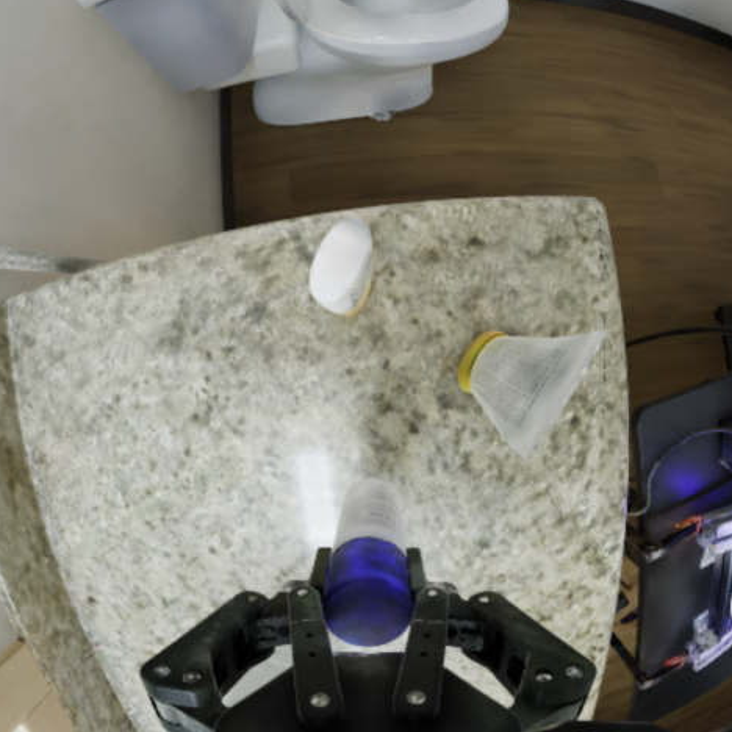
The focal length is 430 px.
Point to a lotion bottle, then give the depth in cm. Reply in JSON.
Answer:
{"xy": [377, 516], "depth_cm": 20.0}

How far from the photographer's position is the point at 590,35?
3.522ft

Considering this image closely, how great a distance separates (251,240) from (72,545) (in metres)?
0.33

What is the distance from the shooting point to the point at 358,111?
109.3 centimetres

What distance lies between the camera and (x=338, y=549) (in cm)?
17.8

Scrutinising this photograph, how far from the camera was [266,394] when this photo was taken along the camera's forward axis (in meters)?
0.30

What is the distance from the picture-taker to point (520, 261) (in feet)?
0.97

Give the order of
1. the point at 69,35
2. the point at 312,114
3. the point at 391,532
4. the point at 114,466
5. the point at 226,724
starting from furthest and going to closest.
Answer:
the point at 312,114
the point at 69,35
the point at 114,466
the point at 391,532
the point at 226,724

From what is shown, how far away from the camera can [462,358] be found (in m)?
0.30

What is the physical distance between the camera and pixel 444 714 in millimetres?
83

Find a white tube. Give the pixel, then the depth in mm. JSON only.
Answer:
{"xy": [531, 391], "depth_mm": 171}

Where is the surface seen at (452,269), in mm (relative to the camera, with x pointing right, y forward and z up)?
(62, 297, 70)

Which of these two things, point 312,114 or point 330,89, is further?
point 312,114

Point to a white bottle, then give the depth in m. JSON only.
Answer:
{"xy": [348, 285], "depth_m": 0.183}

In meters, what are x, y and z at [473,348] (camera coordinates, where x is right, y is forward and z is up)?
(0.073, 0.285, 0.013)

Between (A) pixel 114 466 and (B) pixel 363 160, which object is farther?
(B) pixel 363 160

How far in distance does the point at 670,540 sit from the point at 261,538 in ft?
1.48

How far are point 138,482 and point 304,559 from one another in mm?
153

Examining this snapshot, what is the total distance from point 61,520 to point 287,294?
1.011 feet

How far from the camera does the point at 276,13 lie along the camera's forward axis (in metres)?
0.71
